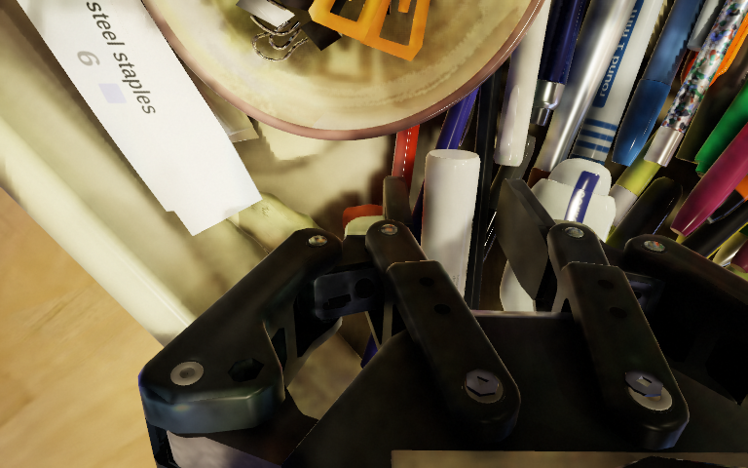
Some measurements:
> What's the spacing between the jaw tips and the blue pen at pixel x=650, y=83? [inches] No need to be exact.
3 inches
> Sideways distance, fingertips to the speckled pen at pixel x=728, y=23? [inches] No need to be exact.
3 inches to the right
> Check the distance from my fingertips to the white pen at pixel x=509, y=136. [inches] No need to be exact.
1 inch
